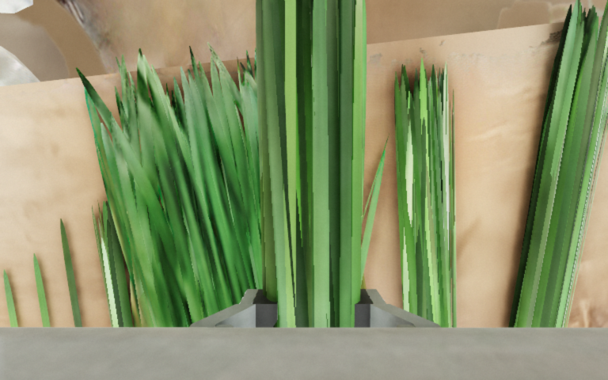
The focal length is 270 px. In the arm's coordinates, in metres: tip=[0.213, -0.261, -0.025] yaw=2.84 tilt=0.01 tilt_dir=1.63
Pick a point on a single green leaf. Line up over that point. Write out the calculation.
Single green leaf: pixel (11, 304)
Going straight down, the gripper lands at: (308, 258)
Gap right in the image: about -0.232 m
Gap up in the image: about -0.042 m
Image right, in the arm's axes = (cos(yaw), sin(yaw)) = (cos(2.84), sin(2.84)) = (-0.955, 0.297)
Image up, in the arm's axes = (-sin(yaw), cos(yaw)) = (-0.297, -0.955)
Move = gap right * image right + gap up * image up = -0.232 * (-0.955, 0.297) + (-0.042) * (-0.297, -0.955) = (0.234, -0.029) m
New position = tip + move = (0.213, -0.261) + (0.234, -0.029) = (0.447, -0.290) m
Length of the move = sqrt(0.234^2 + (-0.029)^2) = 0.236 m
Already lined up (within 0.02 m)? 0.236 >= 0.02, so no
